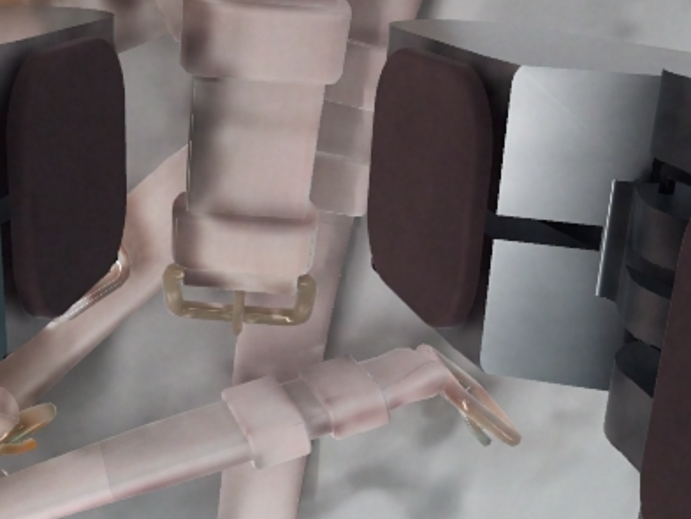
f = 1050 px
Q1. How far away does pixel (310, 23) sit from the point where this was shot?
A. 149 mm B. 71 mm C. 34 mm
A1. A

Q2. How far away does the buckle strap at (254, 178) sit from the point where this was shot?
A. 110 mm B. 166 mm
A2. B

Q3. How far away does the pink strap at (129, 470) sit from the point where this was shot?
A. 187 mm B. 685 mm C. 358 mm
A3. A

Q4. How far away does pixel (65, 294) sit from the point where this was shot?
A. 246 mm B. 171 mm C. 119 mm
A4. C

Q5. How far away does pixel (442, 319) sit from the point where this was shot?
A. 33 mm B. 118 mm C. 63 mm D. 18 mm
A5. B

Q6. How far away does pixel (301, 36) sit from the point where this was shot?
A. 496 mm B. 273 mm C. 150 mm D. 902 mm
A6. C

